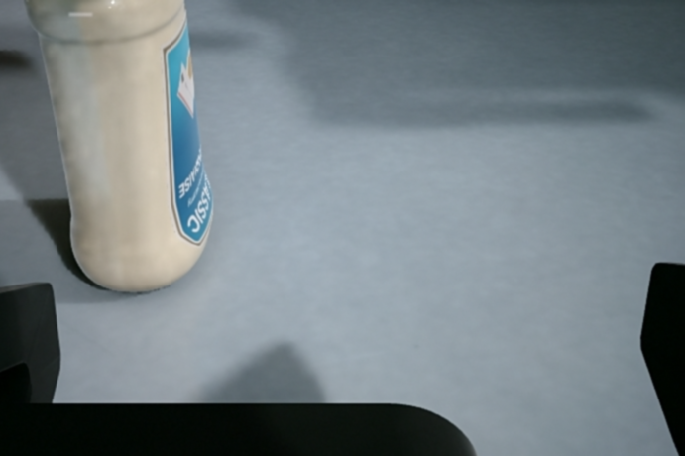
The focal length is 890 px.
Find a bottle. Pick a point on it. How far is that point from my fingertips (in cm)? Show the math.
Where the fingertips would meet: pixel (350, 312), depth ≈ 13.5 cm
Bottle: pixel (131, 229), depth ≈ 26.5 cm
Forward = object depth − fingertip depth = 26.5 − 13.5 = 13.0 cm
Right of the fingertips ≈ -5.8 cm
Down from the fingertips ≈ -1.4 cm
Straight-line distance = √(forward² + right² + down²) = √(13.0² + (-5.8)² + (-1.4)²) = 14.3 cm
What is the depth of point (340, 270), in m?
0.290
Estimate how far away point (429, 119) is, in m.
0.376
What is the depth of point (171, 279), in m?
0.279
